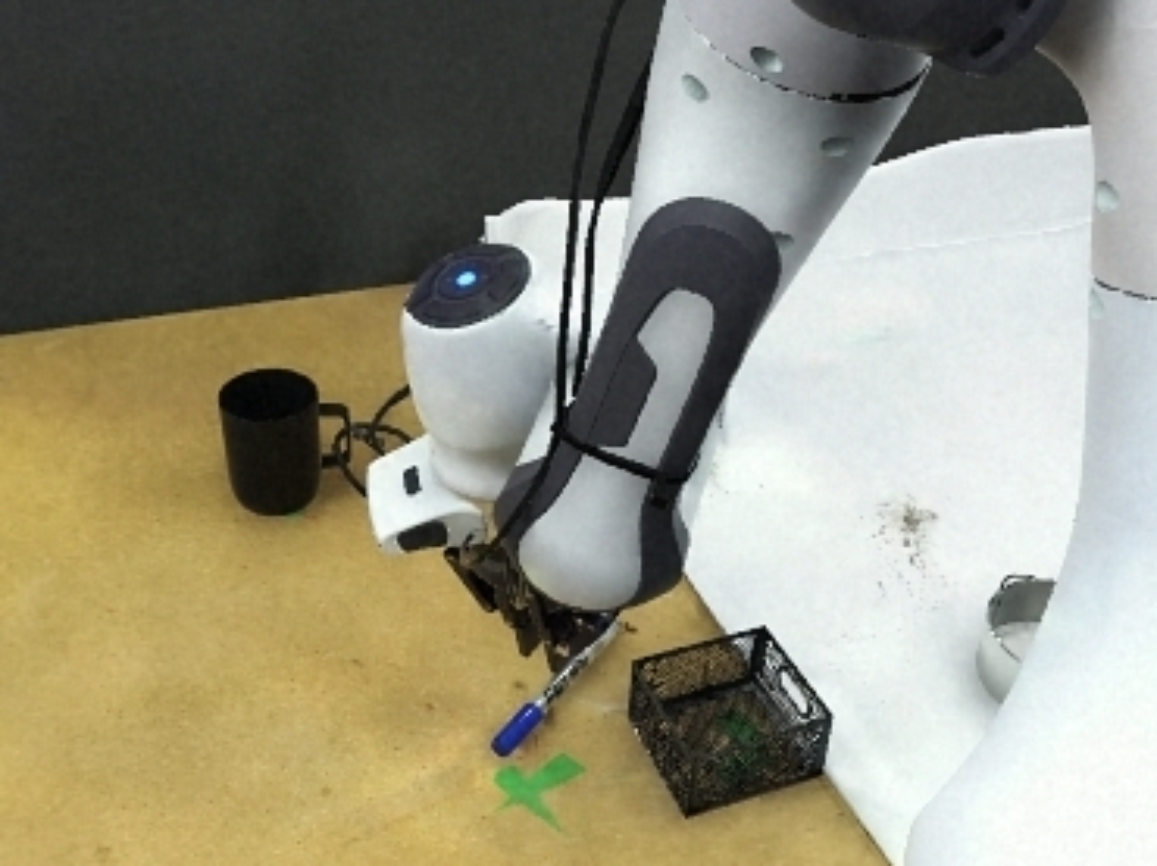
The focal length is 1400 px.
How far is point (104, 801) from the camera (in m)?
0.956
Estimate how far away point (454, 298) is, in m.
0.732
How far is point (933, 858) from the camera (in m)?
0.429
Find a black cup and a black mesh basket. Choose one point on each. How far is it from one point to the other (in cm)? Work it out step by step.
Black cup: pixel (257, 458), depth ≈ 116.1 cm
Black mesh basket: pixel (639, 686), depth ≈ 100.1 cm
Offset across the image ≈ 34.8 cm
Depth offset = 116.1 − 100.1 = 16.0 cm
Total distance = √(offset across the image² + depth offset²) = √(34.8² + 16.0²) = 38.3 cm
